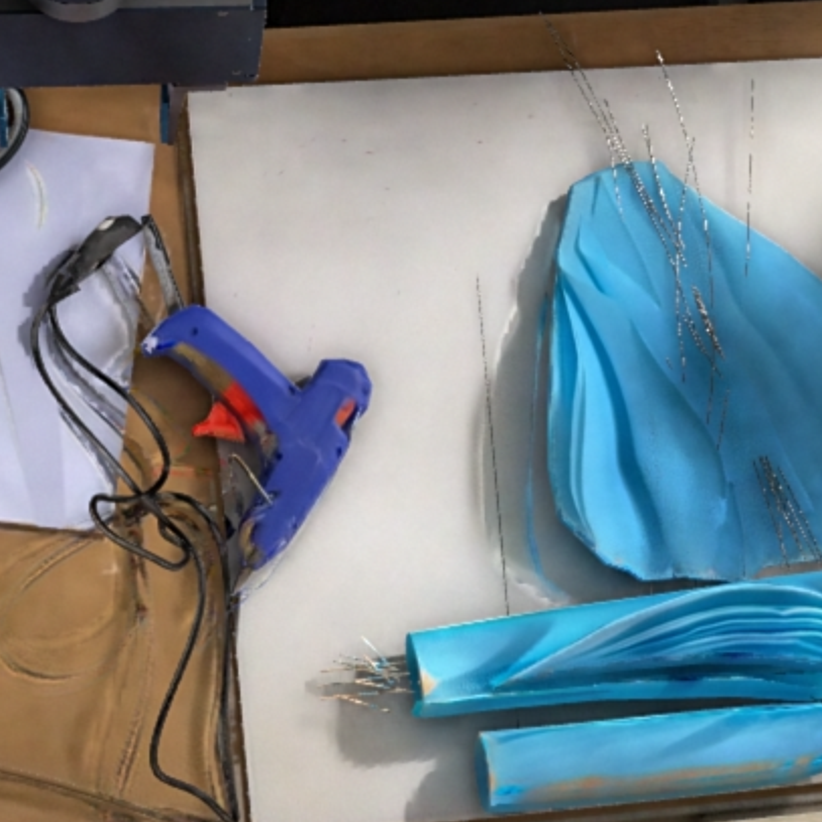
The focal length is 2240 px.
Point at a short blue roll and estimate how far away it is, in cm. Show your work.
Location: (627, 774)
Opposite edges: (699, 711), (708, 793)
Size in pixels = √((708 − 699)² + (793 − 711)²) = 82 px
Real size ≈ 3.9 cm
Depth = focal length × real size / size in pixels = 2240 × 3.9 / 82 = 106.5 cm
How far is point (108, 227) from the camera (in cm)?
115.8
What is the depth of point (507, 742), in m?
1.082
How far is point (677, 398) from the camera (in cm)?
116.8
